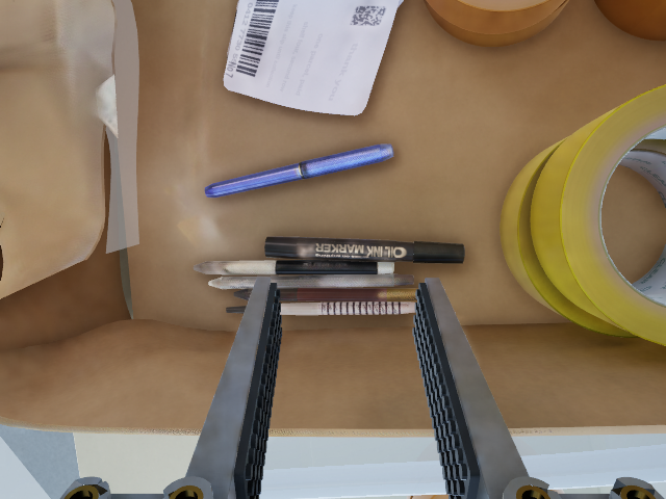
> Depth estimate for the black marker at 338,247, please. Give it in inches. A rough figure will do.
Somewhere near 14 inches.
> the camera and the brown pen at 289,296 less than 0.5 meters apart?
Yep.
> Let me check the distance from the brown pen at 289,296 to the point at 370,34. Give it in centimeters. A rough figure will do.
~18 centimeters
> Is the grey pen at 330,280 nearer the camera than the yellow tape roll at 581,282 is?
Nope.
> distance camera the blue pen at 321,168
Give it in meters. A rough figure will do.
0.37 meters.
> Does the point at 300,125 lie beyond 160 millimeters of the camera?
Yep.
